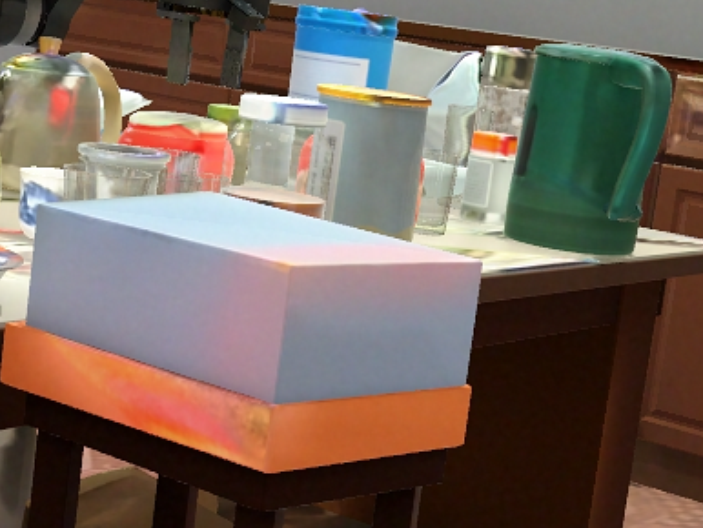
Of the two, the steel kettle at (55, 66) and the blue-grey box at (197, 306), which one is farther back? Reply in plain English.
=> I'd go with the steel kettle.
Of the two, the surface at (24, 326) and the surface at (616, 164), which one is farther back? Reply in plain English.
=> I'd go with the surface at (616, 164).
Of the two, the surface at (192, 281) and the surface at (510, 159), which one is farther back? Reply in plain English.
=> I'd go with the surface at (510, 159).
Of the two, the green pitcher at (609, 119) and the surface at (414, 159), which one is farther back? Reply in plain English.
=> I'd go with the green pitcher at (609, 119).
